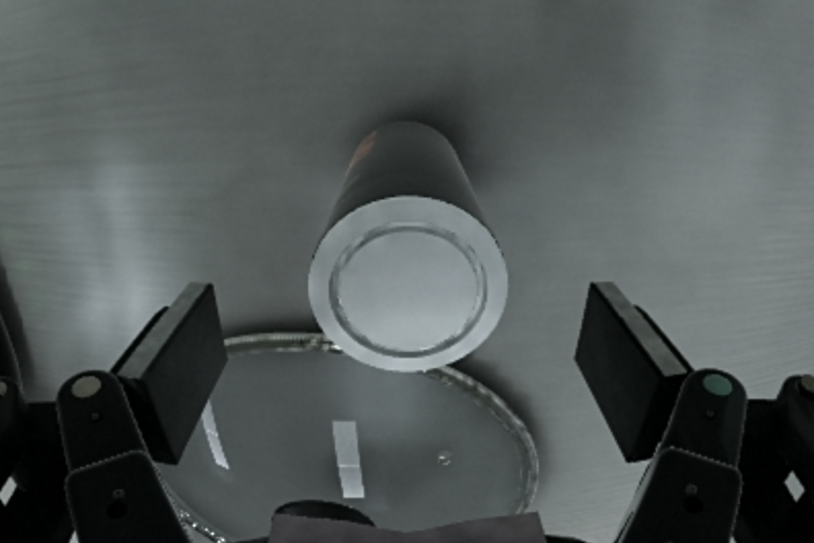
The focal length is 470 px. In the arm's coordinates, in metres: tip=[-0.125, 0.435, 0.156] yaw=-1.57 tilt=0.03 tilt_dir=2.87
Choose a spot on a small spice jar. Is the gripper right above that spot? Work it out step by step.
Small spice jar: at (401, 155)
Where the gripper would land: (401, 205)
Offset right in the image: about 0.000 m
Offset up in the image: about 0.033 m
Image right, in the arm's axes = (cos(yaw), sin(yaw)) = (cos(-1.57), sin(-1.57)) = (0.001, -1.000)
Image up, in the arm's axes = (-sin(yaw), cos(yaw)) = (1.000, 0.001)
Move = offset right * image right + offset up * image up = 0.000 * (0.001, -1.000) + 0.033 * (1.000, 0.001) = (0.033, 0.000) m
New position = tip + move = (-0.125, 0.435) + (0.033, 0.000) = (-0.092, 0.435) m
Length of the move = sqrt(0.033^2 + 0.000^2) = 0.033 m
Lined up (within 0.02 m)? 0.033 >= 0.02, so no
